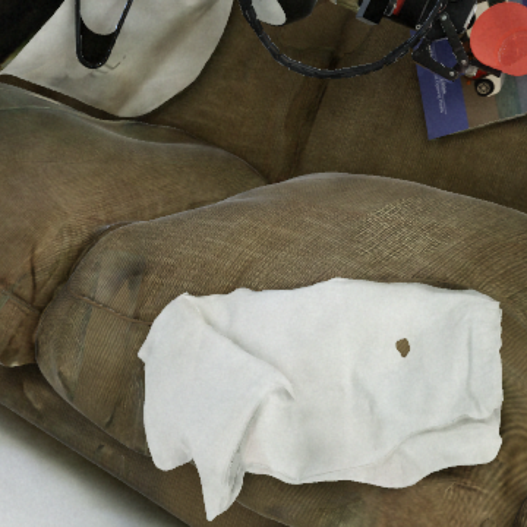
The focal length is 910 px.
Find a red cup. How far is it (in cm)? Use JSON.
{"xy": [514, 38], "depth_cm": 111.3}
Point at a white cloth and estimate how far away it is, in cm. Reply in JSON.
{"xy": [256, 363], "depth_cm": 80.2}
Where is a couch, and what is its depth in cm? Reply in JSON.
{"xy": [16, 198], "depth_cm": 107.5}
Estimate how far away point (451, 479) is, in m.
0.711
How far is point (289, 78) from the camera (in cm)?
129.6
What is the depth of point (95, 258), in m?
1.001
